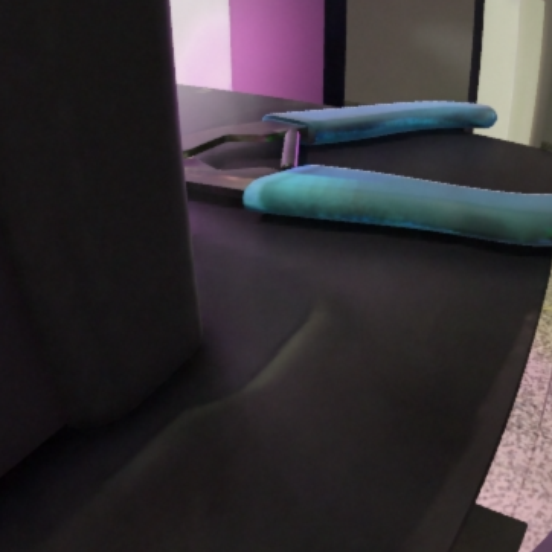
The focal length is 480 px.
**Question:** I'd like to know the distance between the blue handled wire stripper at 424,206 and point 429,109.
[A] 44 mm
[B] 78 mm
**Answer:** B

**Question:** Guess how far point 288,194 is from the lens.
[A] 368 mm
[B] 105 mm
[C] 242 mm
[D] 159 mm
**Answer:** B

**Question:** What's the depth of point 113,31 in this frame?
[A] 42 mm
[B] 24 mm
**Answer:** A

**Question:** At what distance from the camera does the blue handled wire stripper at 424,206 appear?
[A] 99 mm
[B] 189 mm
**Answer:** A

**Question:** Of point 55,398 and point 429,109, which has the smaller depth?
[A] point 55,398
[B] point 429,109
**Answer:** A

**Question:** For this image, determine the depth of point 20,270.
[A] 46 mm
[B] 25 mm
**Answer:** A

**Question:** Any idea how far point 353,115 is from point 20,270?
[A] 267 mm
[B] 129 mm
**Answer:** B

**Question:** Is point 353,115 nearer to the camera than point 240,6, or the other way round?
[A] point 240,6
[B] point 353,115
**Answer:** B

